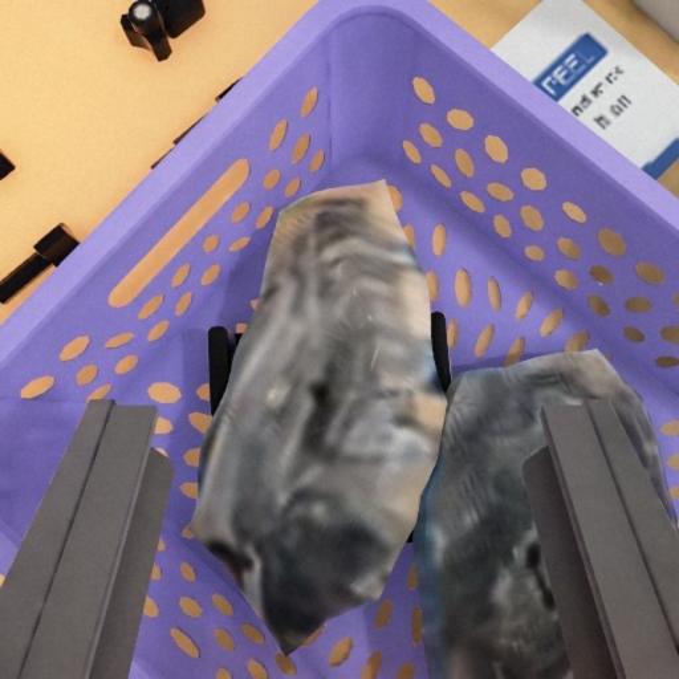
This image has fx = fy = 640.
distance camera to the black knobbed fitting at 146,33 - 23cm
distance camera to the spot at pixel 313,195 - 20cm
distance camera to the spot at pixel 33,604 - 9cm
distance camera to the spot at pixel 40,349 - 17cm
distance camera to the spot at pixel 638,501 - 10cm
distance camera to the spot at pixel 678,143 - 23cm
